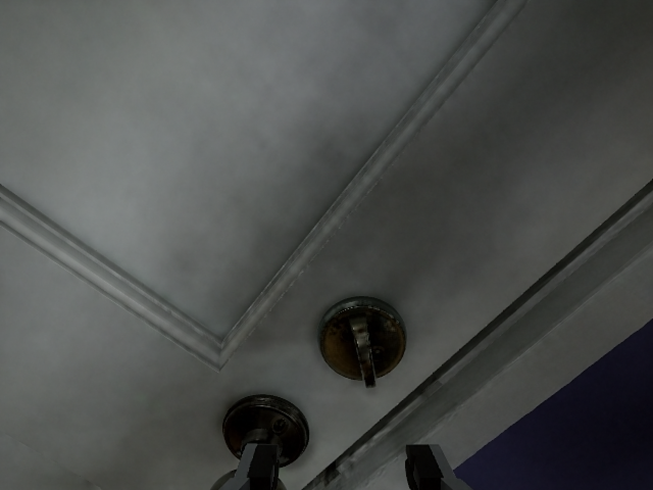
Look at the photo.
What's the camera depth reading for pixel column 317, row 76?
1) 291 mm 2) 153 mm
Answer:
2
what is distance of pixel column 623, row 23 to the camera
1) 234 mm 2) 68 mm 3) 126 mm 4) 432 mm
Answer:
3
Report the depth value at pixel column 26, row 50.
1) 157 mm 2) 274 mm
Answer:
1
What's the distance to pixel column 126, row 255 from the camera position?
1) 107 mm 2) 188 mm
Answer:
2
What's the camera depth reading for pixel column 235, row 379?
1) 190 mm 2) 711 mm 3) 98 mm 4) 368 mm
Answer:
1
